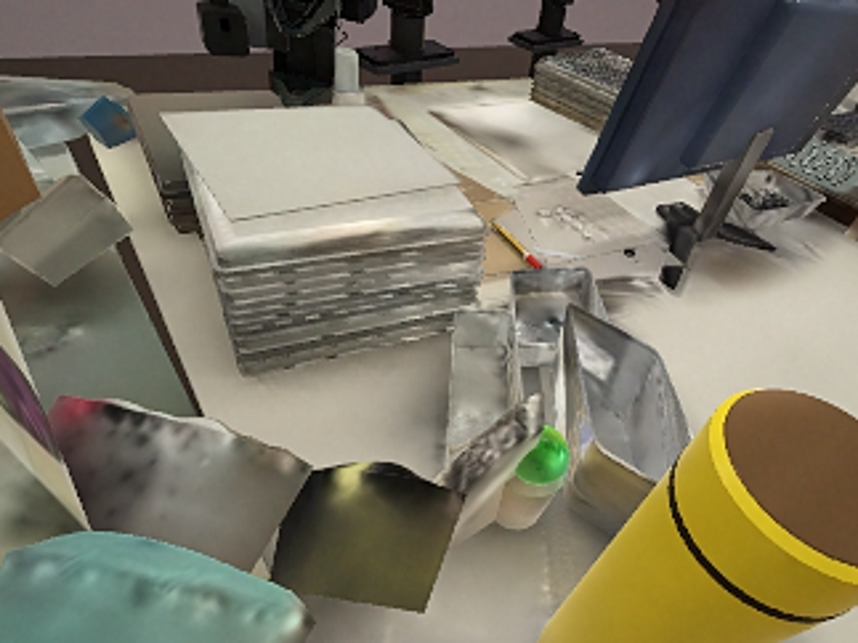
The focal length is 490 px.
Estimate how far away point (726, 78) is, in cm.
49.4
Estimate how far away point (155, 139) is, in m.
0.507
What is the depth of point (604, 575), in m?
0.201
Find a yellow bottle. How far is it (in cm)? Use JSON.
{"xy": [806, 508], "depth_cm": 12.4}
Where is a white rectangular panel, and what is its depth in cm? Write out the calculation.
Pixel: (274, 160)
Edges: (193, 167), (435, 158)
Apparent size = sqrt((435 - 193)^2 + (167 - 158)^2) = 242 px
Real size ≈ 19.8 cm
Distance from the camera = focal length * real size / apparent size = 490 * 19.8 / 242 = 40.1 cm
